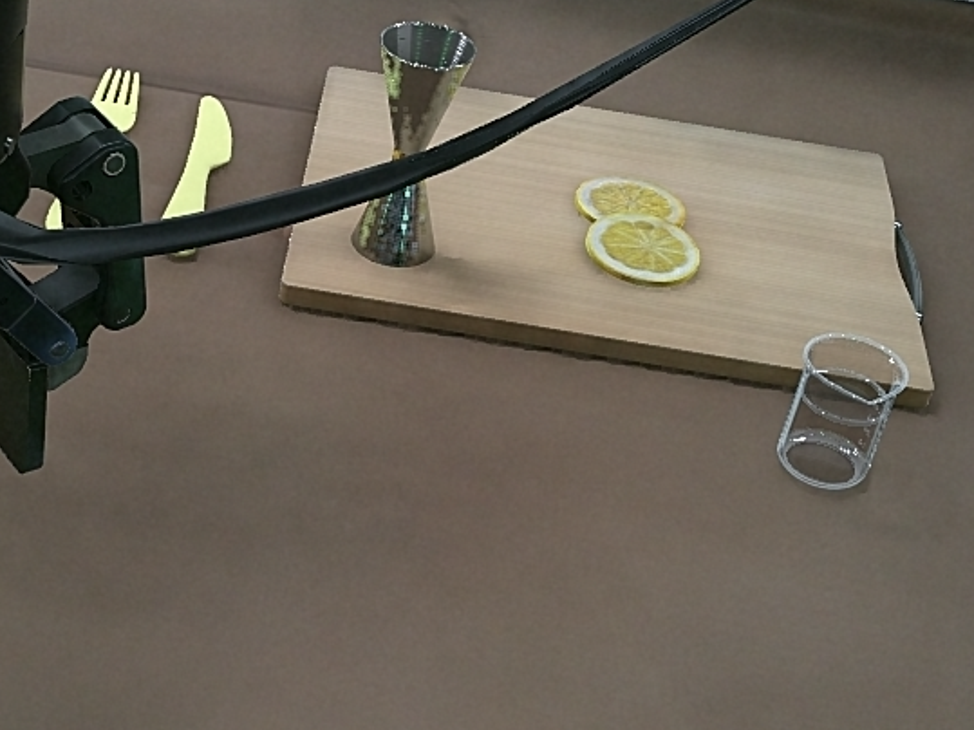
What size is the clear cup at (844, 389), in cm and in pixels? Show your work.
Physical size: about 7.3 cm
Edges: (804, 481), (868, 337)
Size in pixels = sqrt((868 - 804)^2 + (481 - 337)^2) = 158 px
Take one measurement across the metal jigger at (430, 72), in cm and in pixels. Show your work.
Physical size: about 5.4 cm
Edges: (425, 21), (437, 130)
Size in pixels = sqrt((437 - 425)^2 + (130 - 21)^2) = 110 px
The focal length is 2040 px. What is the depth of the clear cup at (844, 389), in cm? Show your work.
Depth = focal length * physical size / size in pixels = 2040 * 7.3 / 158 = 94.3 cm
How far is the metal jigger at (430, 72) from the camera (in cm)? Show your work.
Depth = focal length * physical size / size in pixels = 2040 * 5.4 / 110 = 100.1 cm
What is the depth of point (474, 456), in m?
0.951
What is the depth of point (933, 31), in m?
1.374
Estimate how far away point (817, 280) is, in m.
1.082
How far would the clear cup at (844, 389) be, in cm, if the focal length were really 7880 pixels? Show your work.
Depth = focal length * physical size / size in pixels = 7880 * 7.3 / 158 = 364.1 cm
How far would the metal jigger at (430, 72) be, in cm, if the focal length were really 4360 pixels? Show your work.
Depth = focal length * physical size / size in pixels = 4360 * 5.4 / 110 = 214.0 cm
